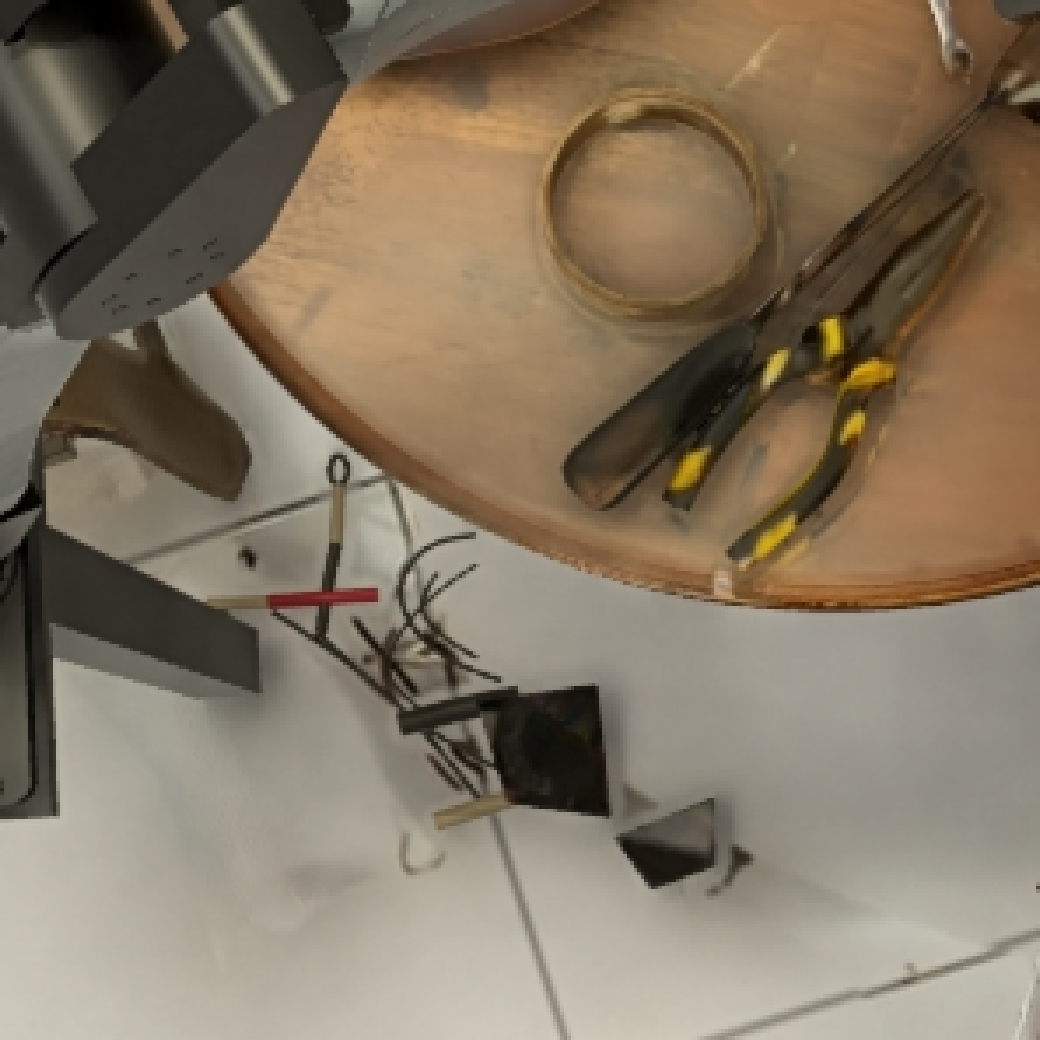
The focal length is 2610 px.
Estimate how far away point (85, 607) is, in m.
1.18
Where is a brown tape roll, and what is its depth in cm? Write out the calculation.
Position in the image: (586, 124)
Edges: (654, 87), (654, 322)
Size in pixels = 322 − 87 = 235 px
Physical size ≈ 9.0 cm
Depth = focal length × physical size ÷ size in pixels = 2610 × 9.0 ÷ 235 = 100.0 cm
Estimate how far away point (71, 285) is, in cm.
65.0
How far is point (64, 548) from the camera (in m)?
1.15
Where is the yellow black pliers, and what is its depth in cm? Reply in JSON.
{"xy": [852, 355], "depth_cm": 100.0}
